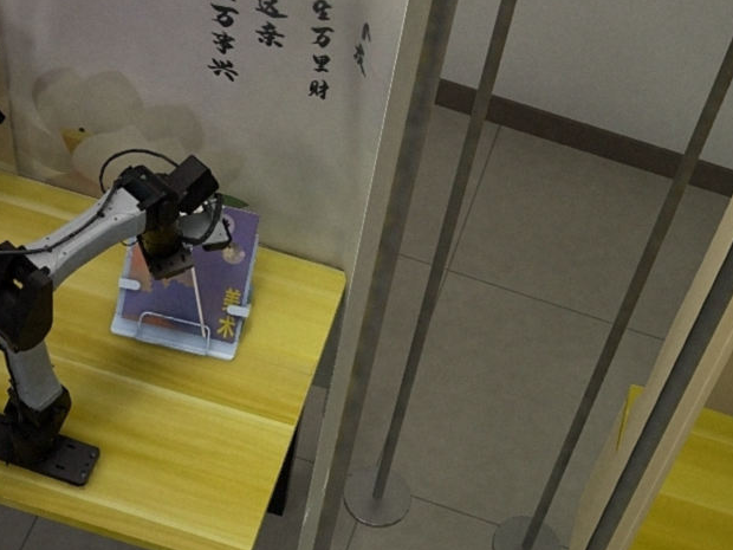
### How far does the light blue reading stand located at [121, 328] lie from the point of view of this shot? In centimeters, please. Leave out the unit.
278

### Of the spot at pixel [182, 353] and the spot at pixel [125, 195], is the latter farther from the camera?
nope

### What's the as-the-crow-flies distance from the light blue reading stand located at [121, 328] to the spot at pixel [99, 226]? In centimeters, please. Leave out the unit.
49

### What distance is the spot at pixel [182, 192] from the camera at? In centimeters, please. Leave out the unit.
243

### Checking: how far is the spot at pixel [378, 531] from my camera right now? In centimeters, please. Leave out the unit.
346

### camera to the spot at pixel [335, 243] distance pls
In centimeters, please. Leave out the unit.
286

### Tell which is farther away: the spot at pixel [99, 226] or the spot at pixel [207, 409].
spot at pixel [207, 409]

